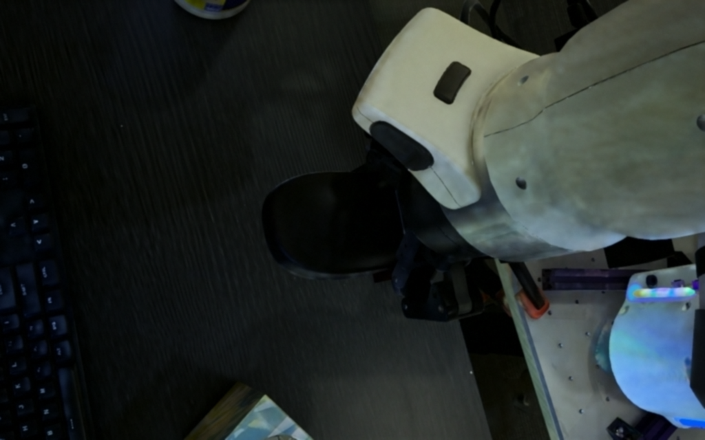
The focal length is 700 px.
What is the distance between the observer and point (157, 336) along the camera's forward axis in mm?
704

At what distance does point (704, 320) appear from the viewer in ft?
0.926

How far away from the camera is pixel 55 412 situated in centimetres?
63.6

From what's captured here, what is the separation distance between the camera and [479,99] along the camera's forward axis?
0.309m

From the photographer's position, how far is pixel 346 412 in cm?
76.0

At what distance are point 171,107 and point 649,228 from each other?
58.2 cm

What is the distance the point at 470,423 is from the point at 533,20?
1.273 metres

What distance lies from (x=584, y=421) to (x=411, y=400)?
21.0 centimetres

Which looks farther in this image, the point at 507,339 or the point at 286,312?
the point at 507,339

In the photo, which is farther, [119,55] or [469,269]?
[469,269]

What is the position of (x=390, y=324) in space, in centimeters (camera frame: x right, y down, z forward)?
(4.3, 11.7, 78.8)

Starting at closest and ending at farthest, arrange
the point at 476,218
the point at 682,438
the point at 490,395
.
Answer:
the point at 476,218
the point at 682,438
the point at 490,395

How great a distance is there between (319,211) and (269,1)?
0.404 meters

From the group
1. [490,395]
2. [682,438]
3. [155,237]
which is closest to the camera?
[155,237]

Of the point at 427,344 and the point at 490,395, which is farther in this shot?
the point at 490,395

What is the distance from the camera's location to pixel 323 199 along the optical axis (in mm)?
469

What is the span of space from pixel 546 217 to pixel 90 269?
1.742ft

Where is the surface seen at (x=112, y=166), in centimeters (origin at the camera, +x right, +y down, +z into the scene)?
(-24.2, -5.4, 70.8)

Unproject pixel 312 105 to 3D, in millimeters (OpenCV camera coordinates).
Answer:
(-45, -128, 787)

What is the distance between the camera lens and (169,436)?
69.7 centimetres

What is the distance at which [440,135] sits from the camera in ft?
0.993

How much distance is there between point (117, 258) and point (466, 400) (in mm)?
417

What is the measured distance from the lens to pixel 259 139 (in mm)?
762
